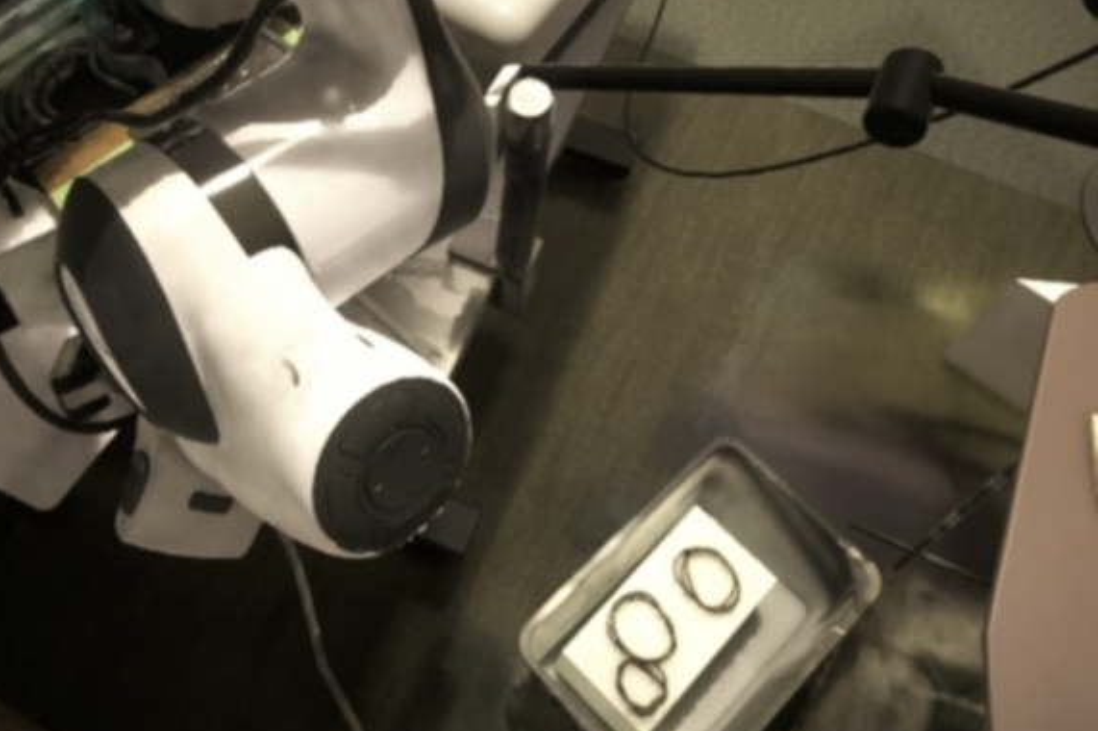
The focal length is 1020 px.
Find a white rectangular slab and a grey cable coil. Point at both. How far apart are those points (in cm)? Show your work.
White rectangular slab: at (670, 653), depth ~ 129.0 cm
Grey cable coil: at (122, 66), depth ~ 83.0 cm
Gap in the image plane ~ 85.2 cm
Depth gap = 129.0 - 83.0 = 46.0 cm
Straight-line distance = sqrt(gap in the image plane**2 + depth gap**2) = sqrt(85.2**2 + 46.0**2) = 96.8 cm
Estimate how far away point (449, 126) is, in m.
0.399
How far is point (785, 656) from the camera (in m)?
1.348
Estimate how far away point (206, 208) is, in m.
0.356
